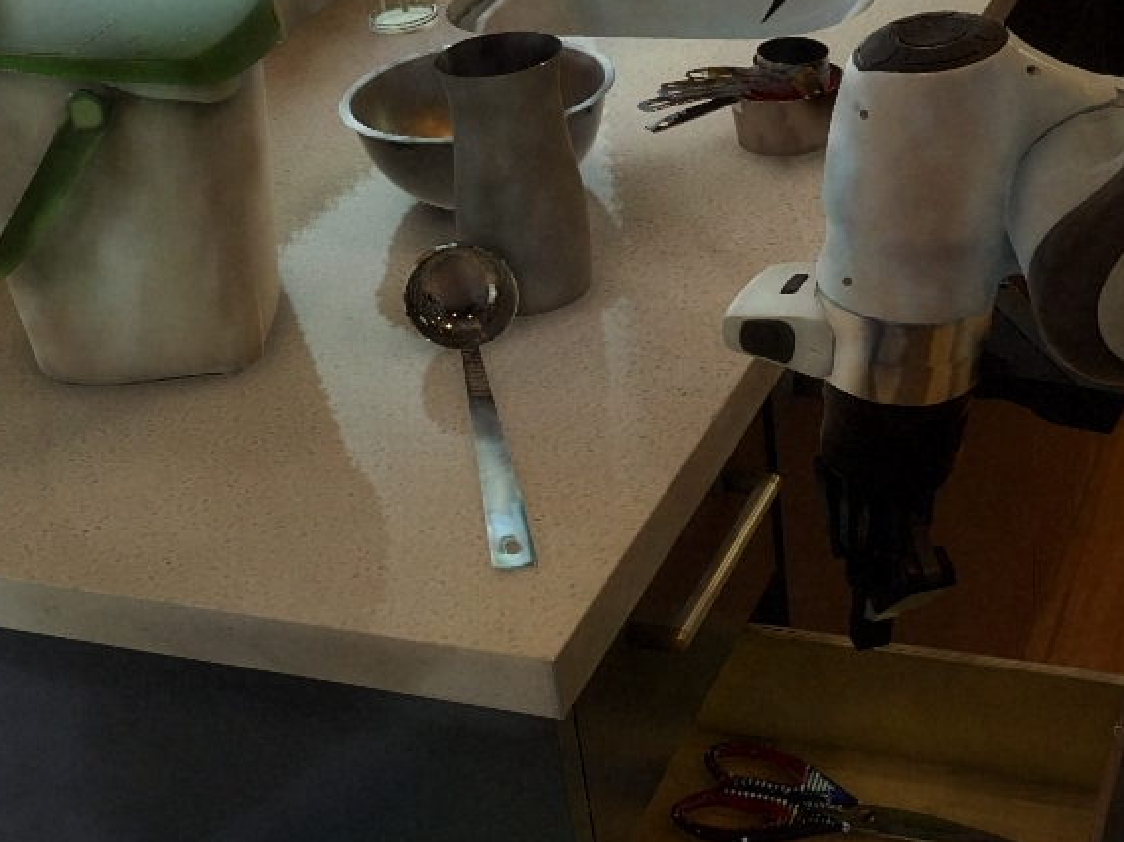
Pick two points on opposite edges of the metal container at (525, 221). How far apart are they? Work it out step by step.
Physical size ≈ 17.7 cm
Edge pixels: (495, 33), (535, 313)
Apparent size = √((535 − 495)² + (313 − 33)²) = 283 px
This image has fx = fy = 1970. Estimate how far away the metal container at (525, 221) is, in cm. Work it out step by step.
Distance = focal length × physical size / apparent size = 1970 × 17.7 / 283 = 123.2 cm
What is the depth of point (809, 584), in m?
1.37
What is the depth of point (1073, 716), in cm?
123.6
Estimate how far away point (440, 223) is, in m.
1.39
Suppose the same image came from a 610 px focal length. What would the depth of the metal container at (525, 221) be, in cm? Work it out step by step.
Distance = focal length × physical size / apparent size = 610 × 17.7 / 283 = 38.2 cm
